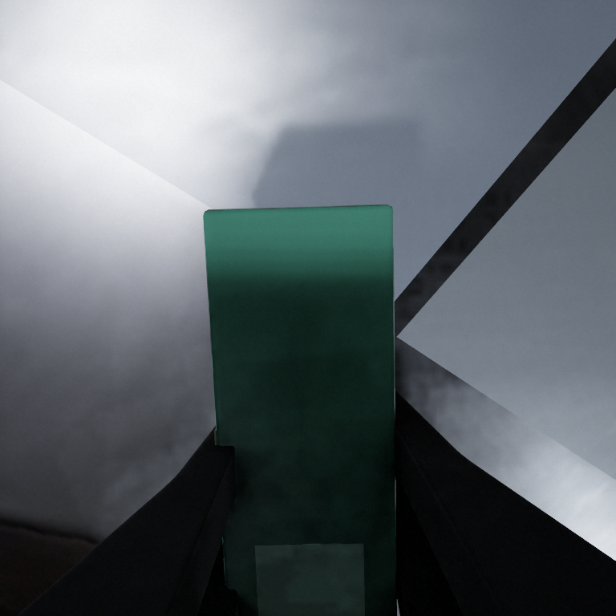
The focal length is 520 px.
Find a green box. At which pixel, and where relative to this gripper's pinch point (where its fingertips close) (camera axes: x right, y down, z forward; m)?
[318, 366], offset (0.001, -0.014, -0.028)

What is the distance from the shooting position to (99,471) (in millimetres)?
173

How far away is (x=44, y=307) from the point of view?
13.9 centimetres

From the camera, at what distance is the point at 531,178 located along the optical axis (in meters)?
0.124

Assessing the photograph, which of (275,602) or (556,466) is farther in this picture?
(556,466)

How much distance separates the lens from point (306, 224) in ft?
0.278

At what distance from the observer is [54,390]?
0.507ft

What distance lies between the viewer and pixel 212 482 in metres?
0.078

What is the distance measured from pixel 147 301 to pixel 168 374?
2.5cm

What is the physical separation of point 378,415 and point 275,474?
21mm

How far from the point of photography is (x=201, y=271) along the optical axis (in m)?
0.135

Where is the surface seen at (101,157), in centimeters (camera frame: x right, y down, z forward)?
(-4.7, -3.4, 11.9)

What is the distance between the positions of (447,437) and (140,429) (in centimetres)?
9.8

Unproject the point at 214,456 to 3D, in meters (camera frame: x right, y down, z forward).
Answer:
(-0.015, 0.024, 0.086)

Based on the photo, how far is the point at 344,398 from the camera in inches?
3.49

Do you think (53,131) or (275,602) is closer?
(275,602)

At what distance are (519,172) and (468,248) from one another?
0.070 ft

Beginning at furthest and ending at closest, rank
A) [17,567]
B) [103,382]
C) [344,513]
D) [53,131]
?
1. [17,567]
2. [103,382]
3. [53,131]
4. [344,513]
